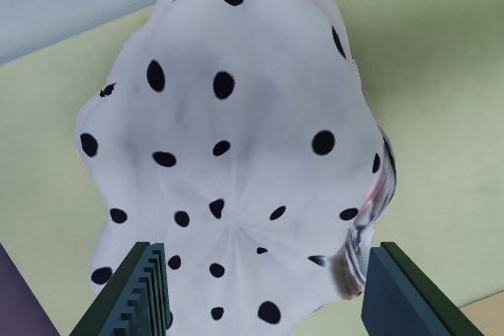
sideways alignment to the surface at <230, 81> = 12 mm to the left
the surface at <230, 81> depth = 160 mm
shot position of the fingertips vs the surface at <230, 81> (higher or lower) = lower
